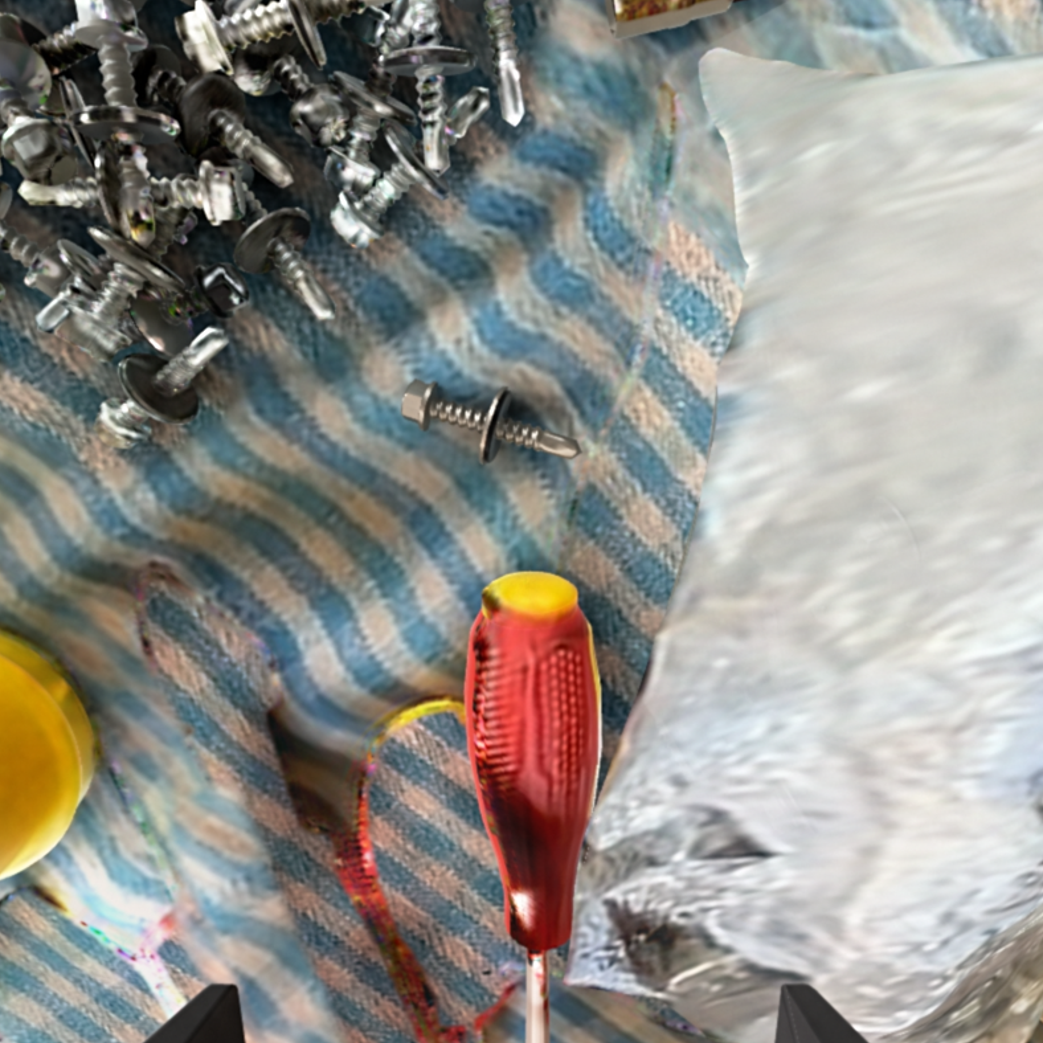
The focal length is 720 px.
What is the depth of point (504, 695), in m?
0.12
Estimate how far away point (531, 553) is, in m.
0.13
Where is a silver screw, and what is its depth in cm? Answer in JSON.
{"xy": [413, 407], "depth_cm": 12.0}
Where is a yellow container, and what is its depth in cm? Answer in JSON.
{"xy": [40, 767], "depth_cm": 13.0}
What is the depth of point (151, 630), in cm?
14.0
